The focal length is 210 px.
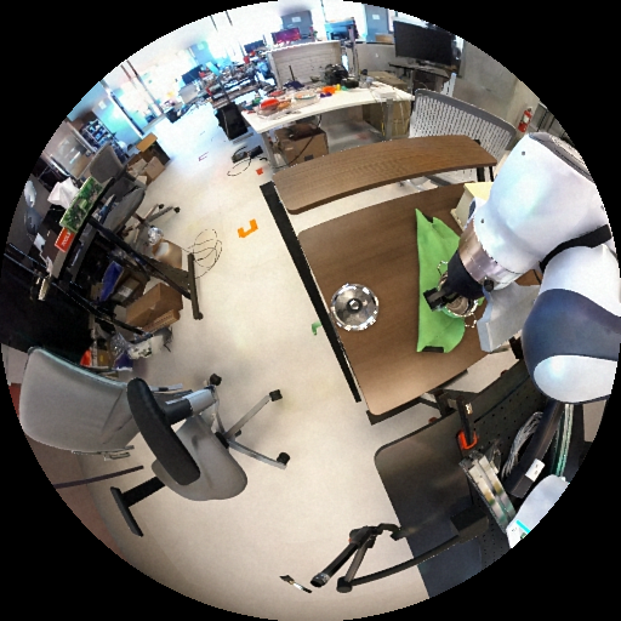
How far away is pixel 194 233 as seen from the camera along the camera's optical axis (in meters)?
1.524

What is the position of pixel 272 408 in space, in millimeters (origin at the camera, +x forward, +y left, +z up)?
(1074, 208, -531)

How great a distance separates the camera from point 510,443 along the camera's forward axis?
0.236 m

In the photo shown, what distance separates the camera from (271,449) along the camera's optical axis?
1009 millimetres

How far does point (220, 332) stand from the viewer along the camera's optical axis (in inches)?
48.88

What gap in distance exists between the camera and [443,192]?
47.3 cm

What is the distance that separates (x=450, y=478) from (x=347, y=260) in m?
0.511

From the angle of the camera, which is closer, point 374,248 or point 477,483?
point 477,483

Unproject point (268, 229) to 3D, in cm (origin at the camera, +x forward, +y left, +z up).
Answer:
(138.5, 28.7, 55.3)

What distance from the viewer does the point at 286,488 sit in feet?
3.045

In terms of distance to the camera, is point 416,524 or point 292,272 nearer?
point 416,524

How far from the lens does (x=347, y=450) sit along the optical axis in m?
0.949

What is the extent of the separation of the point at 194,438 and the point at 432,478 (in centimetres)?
72.4

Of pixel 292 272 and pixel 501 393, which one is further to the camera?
pixel 292 272

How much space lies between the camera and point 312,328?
45.49 inches

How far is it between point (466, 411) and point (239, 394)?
1.132 m

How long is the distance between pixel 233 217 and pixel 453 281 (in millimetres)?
1618
